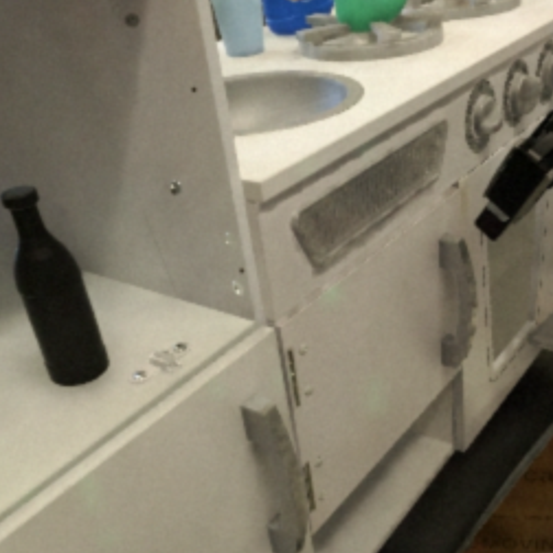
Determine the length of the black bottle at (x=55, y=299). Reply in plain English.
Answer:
It's 98 mm long.
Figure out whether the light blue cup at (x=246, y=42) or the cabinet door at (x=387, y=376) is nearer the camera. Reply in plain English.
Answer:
the cabinet door
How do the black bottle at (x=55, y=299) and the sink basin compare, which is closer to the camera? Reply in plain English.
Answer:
the black bottle
